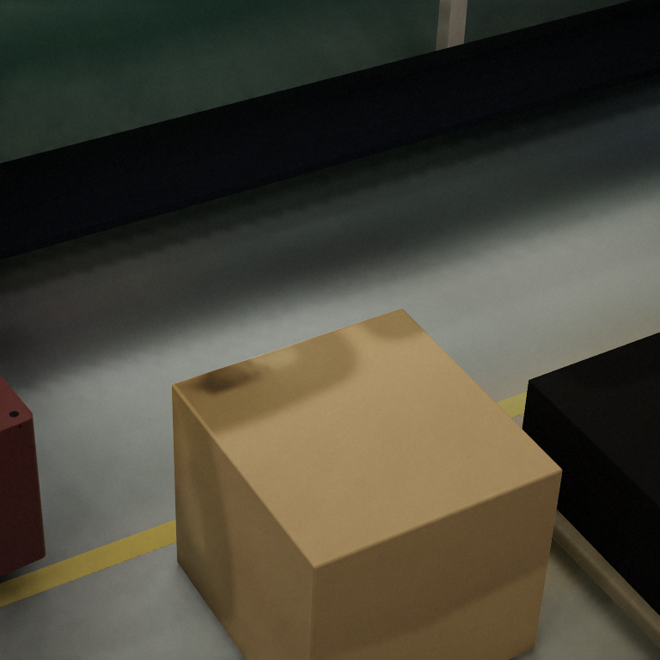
- quick check: the carton @ (309, 473) or the surface at (292, 169) closer to cam?
[A] the surface at (292, 169) [B] the carton @ (309, 473)
- [B]
- Along the viewing direction, how far away is the surface at (210, 615)?
[A] 4.2 ft [B] 7.8 ft
- [B]
- So how far away from us is the surface at (648, 516) in this picture?
[A] 4.8 ft [B] 7.4 ft
- [B]
